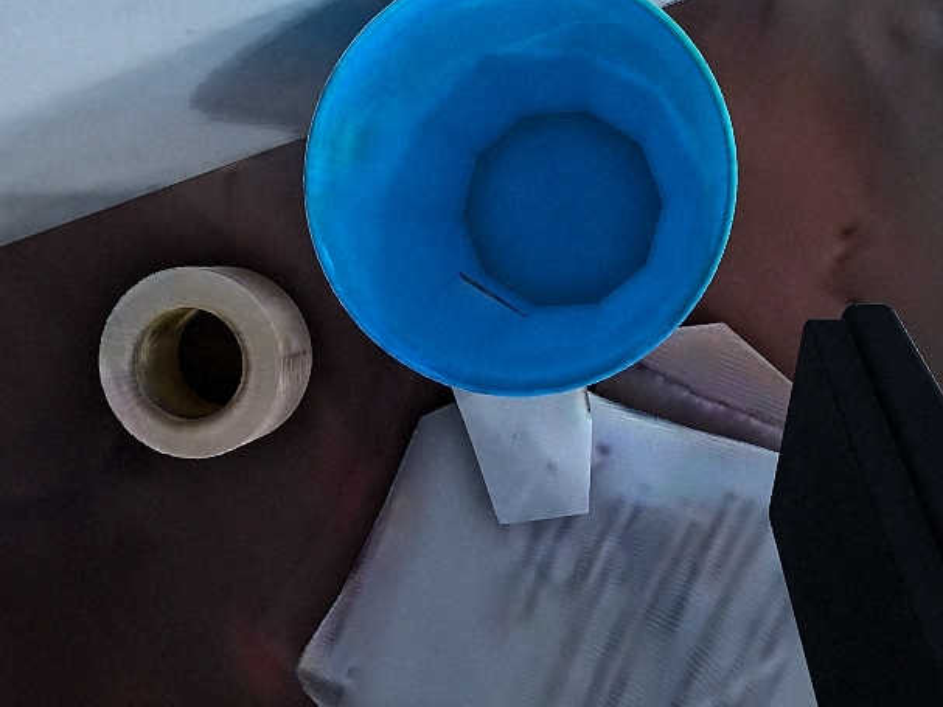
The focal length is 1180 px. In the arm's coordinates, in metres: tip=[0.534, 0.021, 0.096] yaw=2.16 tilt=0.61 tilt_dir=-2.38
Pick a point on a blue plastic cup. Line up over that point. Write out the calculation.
Blue plastic cup: at (584, 153)
Spot straight below the gripper: (518, 352)
Gap right in the image: about 0.009 m
Gap up in the image: about 0.047 m
Image right, in the arm's axes = (cos(yaw), sin(yaw)) = (cos(2.16), sin(2.16)) = (-0.556, 0.831)
Image up, in the arm's axes = (-sin(yaw), cos(yaw)) = (-0.831, -0.556)
Move = gap right * image right + gap up * image up = 0.009 * (-0.556, 0.831) + 0.047 * (-0.831, -0.556) = (-0.044, -0.019) m
New position = tip + move = (0.534, 0.021) + (-0.044, -0.019) = (0.490, 0.002) m
Distance to move = sqrt((-0.044)^2 + (-0.019)^2) = 0.048 m
Lined up already (within 0.02 m)? 0.048 >= 0.02, so no
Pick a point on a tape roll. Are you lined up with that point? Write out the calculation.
Tape roll: at (146, 309)
Spot straight below the gripper: (518, 352)
Gap right in the image: about -0.095 m
Gap up in the image: about 0.008 m
Image right, in the arm's axes = (cos(yaw), sin(yaw)) = (cos(2.16), sin(2.16)) = (-0.556, 0.831)
Image up, in the arm's axes = (-sin(yaw), cos(yaw)) = (-0.831, -0.556)
Move = gap right * image right + gap up * image up = -0.095 * (-0.556, 0.831) + 0.008 * (-0.831, -0.556) = (0.046, -0.083) m
New position = tip + move = (0.534, 0.021) + (0.046, -0.083) = (0.580, -0.062) m
Distance to move = sqrt(0.046^2 + (-0.083)^2) = 0.095 m
Lined up (within 0.02 m)? 0.095 >= 0.02, so no
